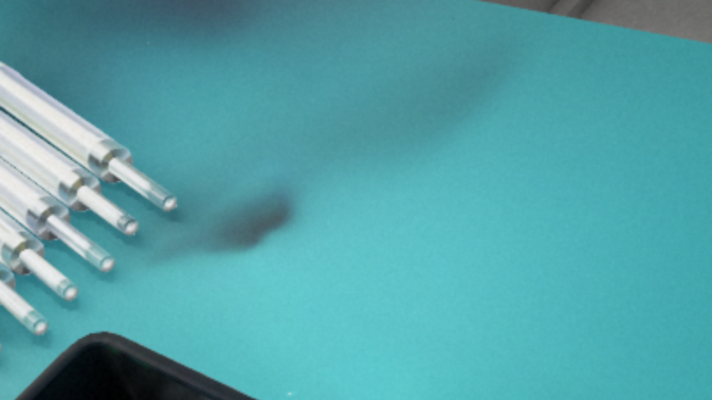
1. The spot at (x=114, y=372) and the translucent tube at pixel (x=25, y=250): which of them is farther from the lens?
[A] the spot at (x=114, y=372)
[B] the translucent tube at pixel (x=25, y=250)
[B] the translucent tube at pixel (x=25, y=250)
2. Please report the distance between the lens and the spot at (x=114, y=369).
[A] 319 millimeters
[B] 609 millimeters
[B] 609 millimeters
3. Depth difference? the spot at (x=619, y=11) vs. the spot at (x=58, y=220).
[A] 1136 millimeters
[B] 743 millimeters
[B] 743 millimeters
